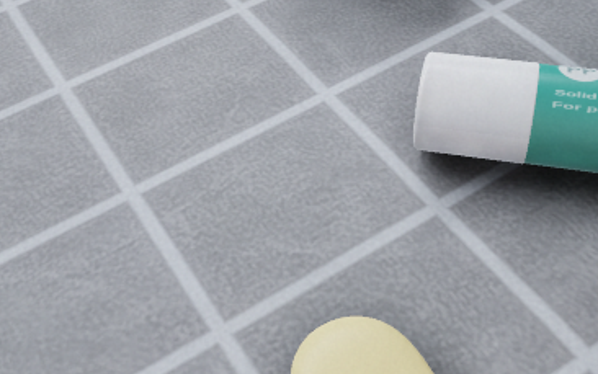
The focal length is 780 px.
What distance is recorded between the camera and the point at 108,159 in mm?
164

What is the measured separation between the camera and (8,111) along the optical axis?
17.6cm

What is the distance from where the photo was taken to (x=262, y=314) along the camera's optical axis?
0.452ft

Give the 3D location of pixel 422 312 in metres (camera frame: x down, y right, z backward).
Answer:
(0.022, 0.021, -0.135)

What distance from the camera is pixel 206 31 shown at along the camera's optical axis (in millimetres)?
189

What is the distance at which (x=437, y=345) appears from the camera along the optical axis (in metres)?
0.131

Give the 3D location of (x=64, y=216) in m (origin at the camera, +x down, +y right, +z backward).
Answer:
(0.006, -0.047, -0.155)

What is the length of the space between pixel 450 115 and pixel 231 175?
46 mm

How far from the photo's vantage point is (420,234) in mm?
146

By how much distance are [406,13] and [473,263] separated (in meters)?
0.072

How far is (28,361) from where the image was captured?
13.5cm

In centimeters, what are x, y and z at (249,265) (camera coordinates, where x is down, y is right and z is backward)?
(1.4, -0.9, -14.4)

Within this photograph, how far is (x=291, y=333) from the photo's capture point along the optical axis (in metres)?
0.135

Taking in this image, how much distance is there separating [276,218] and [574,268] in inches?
2.16

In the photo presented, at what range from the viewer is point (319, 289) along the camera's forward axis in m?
0.140
